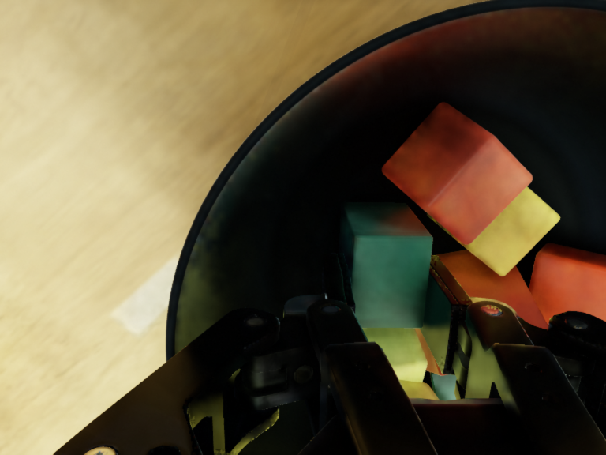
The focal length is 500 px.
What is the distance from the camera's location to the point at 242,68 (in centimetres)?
16.6

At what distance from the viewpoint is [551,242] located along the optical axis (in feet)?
0.626

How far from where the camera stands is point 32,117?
0.544 ft

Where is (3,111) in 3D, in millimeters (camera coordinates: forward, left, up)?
(165, 98, 38)

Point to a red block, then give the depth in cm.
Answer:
[462, 170], 13.9 cm

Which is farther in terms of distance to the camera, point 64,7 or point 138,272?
point 138,272

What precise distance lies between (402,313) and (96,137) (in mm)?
116

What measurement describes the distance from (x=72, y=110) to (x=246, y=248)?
0.241ft

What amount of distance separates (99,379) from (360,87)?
0.495ft

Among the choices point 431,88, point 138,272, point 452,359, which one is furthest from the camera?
point 138,272

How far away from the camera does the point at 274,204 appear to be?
169 mm

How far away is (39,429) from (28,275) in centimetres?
6.9

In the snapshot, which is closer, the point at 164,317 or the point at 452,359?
the point at 452,359

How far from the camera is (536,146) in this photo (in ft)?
0.577

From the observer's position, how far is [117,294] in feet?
0.620

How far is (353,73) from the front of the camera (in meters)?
0.127

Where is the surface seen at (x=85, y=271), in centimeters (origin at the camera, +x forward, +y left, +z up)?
(18.5, 8.0, -1.6)

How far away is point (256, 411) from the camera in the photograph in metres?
0.121
